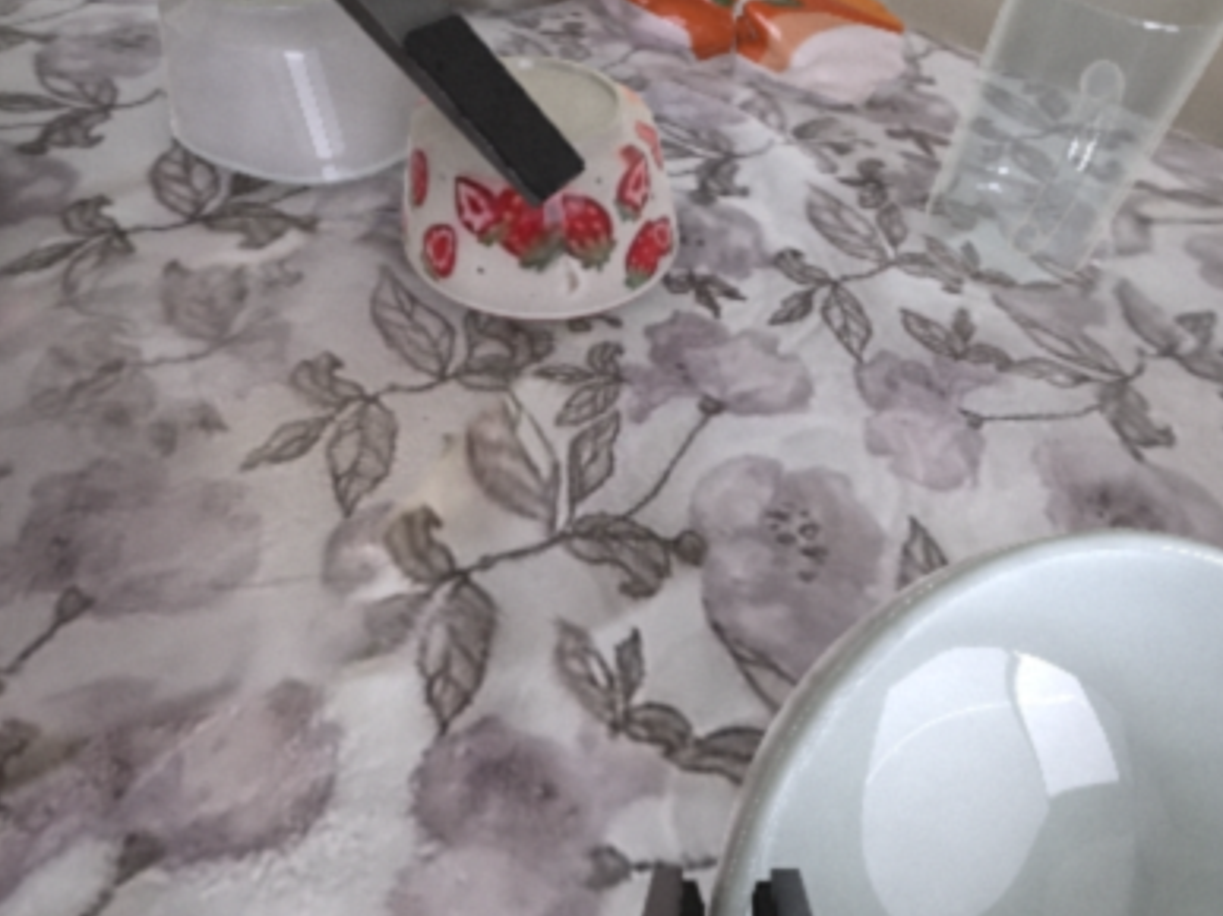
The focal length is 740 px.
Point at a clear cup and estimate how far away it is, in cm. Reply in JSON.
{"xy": [1031, 156], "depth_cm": 29.4}
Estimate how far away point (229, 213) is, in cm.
30.7
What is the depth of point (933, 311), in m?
0.319
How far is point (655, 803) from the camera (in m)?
0.184
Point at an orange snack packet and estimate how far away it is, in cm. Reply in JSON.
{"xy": [861, 42], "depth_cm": 43.9}
